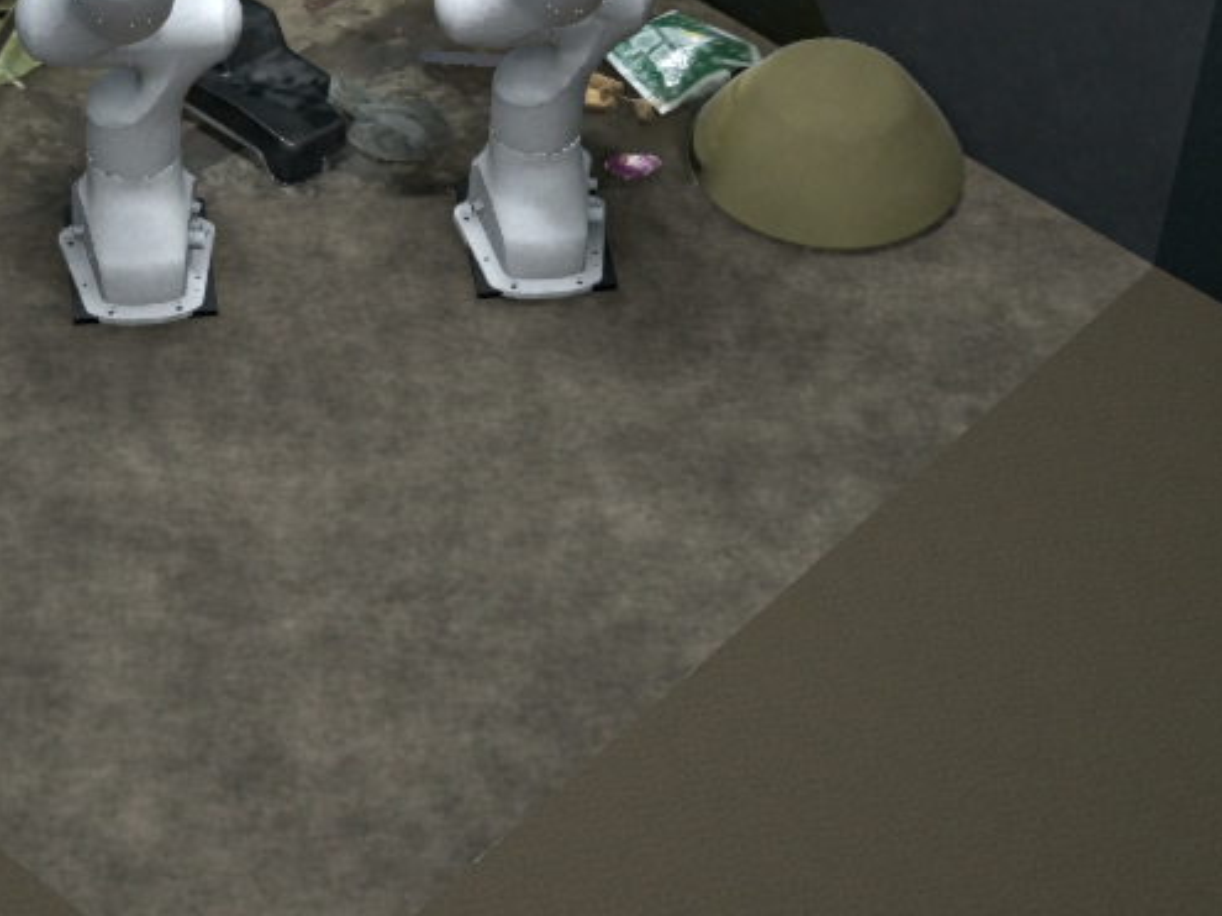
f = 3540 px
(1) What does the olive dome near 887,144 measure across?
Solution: 0.28 m
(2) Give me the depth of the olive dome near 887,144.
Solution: 4.32 m
